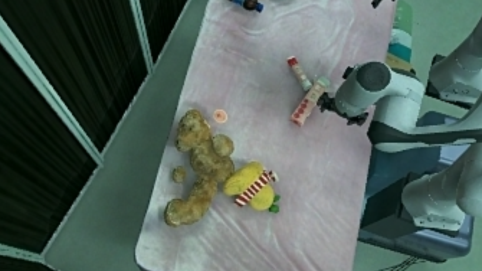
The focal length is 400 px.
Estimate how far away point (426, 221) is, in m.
1.356
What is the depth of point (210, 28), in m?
1.513
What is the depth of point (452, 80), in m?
1.423
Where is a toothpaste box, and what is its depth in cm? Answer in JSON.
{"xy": [301, 111], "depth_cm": 141.5}
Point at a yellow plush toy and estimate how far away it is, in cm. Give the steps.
Position in the image: (253, 189)
Edges: (224, 182), (271, 187)
Size in pixels = √((271 - 224)² + (187 - 182)²) = 47 px
True size ≈ 15.2 cm
Depth = focal length × true size / size in pixels = 400 × 15.2 / 47 = 129.4 cm
